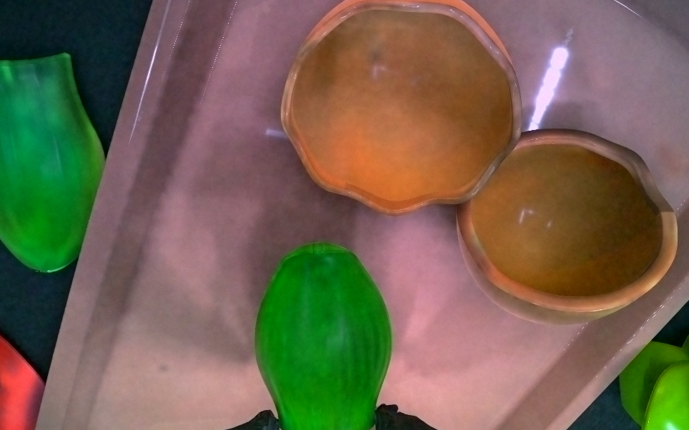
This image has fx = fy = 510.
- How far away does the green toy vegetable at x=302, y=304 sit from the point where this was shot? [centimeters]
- 11.6 centimeters
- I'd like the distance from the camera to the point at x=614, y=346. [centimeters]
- 14.8 centimeters
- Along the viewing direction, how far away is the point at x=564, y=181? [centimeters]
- 12.7 centimeters
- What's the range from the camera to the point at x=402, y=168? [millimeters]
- 114 millimeters
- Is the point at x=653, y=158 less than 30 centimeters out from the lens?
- yes
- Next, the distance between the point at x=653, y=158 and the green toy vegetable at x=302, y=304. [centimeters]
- 9.6 centimeters
